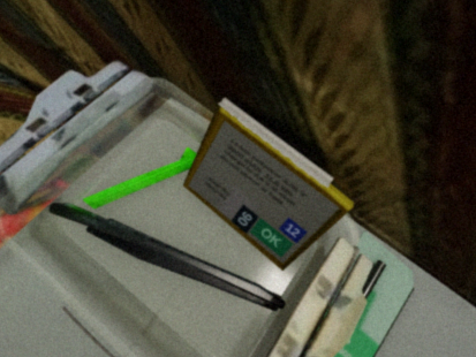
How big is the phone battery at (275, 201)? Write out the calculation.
Physical span ≈ 8.8 cm
Edge pixels: (202, 139), (318, 238)
Span in pixels = √((318 − 202)² + (238 − 139)²) = 153 px
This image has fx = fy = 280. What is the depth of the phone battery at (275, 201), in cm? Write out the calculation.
Distance = focal length × physical span / span in pixels = 280 × 8.8 / 153 = 16.1 cm
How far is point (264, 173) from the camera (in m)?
0.161
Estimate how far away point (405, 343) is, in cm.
17.2
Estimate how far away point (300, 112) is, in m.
0.140
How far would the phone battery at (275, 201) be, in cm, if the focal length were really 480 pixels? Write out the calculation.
Distance = focal length × physical span / span in pixels = 480 × 8.8 / 153 = 27.6 cm
